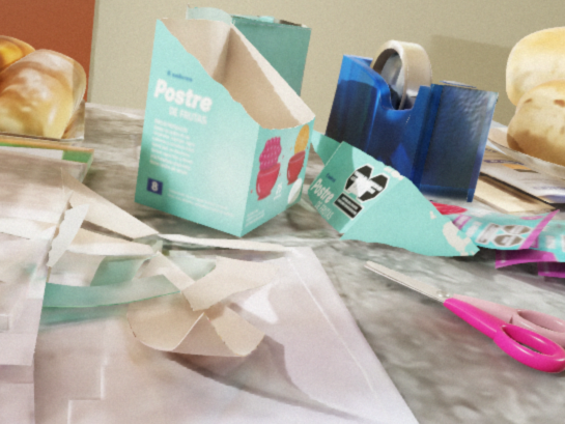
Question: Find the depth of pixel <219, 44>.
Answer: 47.2 cm.

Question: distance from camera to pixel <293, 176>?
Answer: 45.7 cm.

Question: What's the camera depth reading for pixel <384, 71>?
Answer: 66.9 cm.

